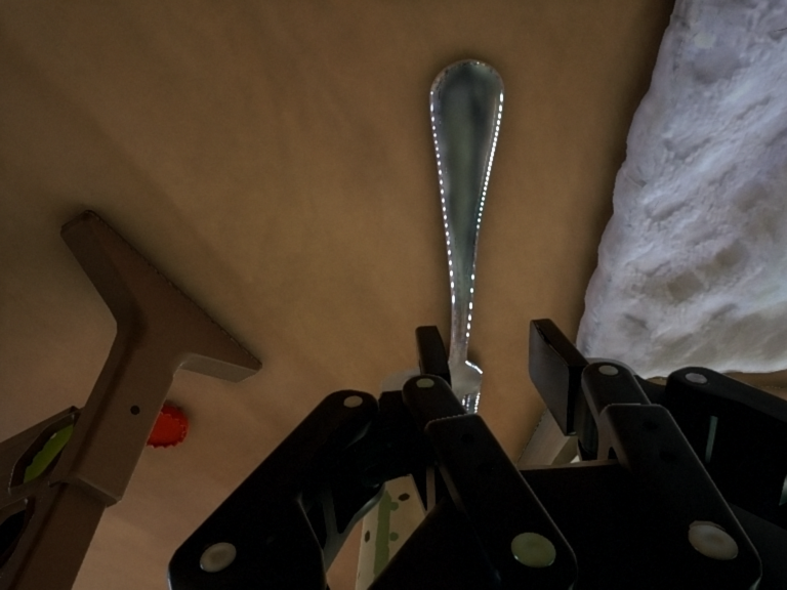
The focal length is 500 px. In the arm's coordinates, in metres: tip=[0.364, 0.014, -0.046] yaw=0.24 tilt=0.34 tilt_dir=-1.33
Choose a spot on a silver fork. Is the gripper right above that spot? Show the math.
Silver fork: pixel (467, 157)
Spot straight below the gripper: (462, 273)
Offset right in the image ≈ 0.000 m
Offset up in the image ≈ 0.047 m
Image right, in the arm's axes = (cos(yaw), sin(yaw)) = (cos(0.24), sin(0.24)) = (0.971, 0.238)
Image up, in the arm's axes = (-sin(yaw), cos(yaw)) = (-0.238, 0.971)
Move = offset right × image right + offset up × image up = 0.000 × (0.971, 0.238) + 0.047 × (-0.238, 0.971) = (-0.011, 0.046) m
New position = tip + move = (0.364, 0.014) + (-0.011, 0.046) = (0.353, 0.060) m
Distance to move = √((-0.011)² + 0.046²) = 0.047 m
Lined up (within 0.02 m)? 0.047 ≥ 0.02, so no
